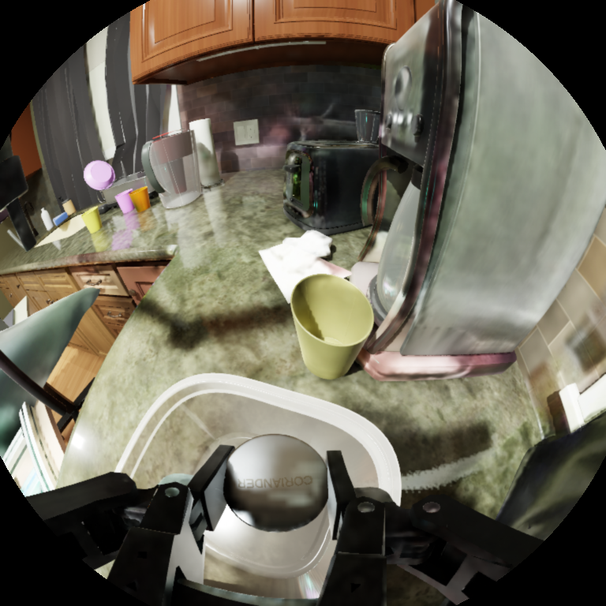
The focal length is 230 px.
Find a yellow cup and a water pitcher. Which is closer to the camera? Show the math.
Yellow cup: at (340, 326), depth ≈ 27.2 cm
Water pitcher: at (175, 175), depth ≈ 58.1 cm
Compare the depths: 27.2 < 58.1
Closer: yellow cup
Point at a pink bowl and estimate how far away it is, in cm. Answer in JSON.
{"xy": [102, 178], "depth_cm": 70.8}
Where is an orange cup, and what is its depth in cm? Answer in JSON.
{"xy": [144, 202], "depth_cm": 68.0}
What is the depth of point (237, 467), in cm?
7.5
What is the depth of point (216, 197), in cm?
69.9
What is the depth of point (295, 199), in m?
0.481
